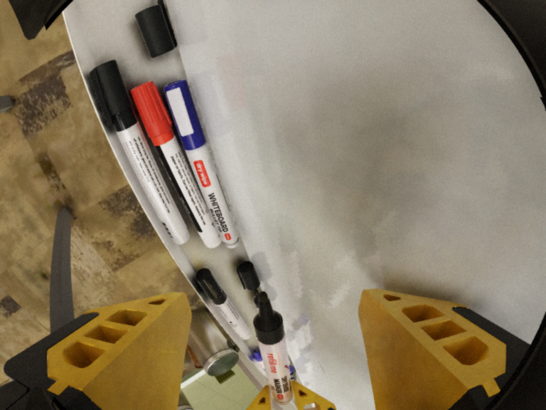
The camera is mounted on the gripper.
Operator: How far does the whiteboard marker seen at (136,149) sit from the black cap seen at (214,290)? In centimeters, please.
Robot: 14.1 centimeters
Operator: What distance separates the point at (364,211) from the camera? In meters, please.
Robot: 0.086 meters
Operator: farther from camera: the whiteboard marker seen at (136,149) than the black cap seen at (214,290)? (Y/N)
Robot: N
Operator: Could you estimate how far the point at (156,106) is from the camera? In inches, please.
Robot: 5.3 inches
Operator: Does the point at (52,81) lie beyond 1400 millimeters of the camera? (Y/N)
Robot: N
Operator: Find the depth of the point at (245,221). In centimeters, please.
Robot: 19.9 centimeters
